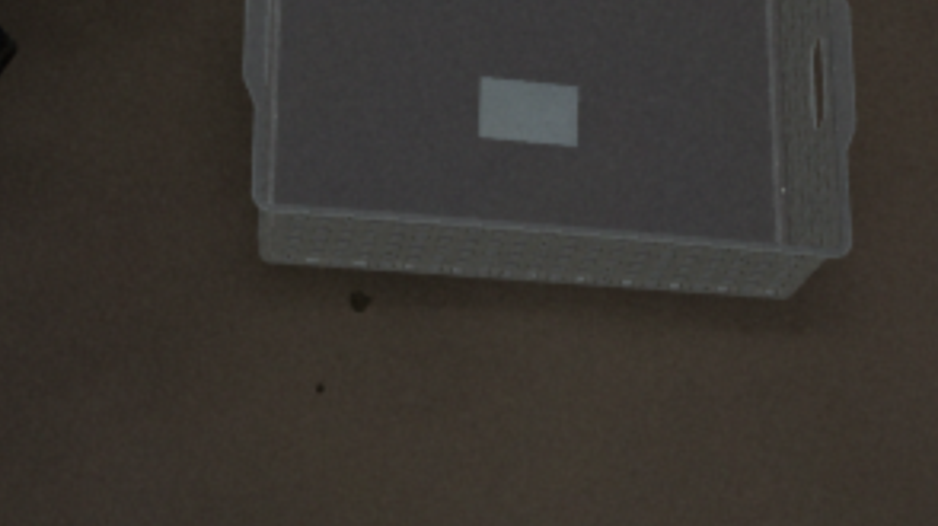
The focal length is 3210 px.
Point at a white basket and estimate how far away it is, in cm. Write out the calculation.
Location: (403, 145)
Opposite edges: (243, 47), (854, 90)
Apparent size = √((854 − 243)² + (90 − 47)²) = 613 px
Physical size ≈ 29.9 cm
Distance = focal length × physical size ÷ apparent size = 3210 × 29.9 ÷ 613 = 156.6 cm
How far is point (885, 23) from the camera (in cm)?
167.4
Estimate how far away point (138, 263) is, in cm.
156.4
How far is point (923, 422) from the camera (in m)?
1.578
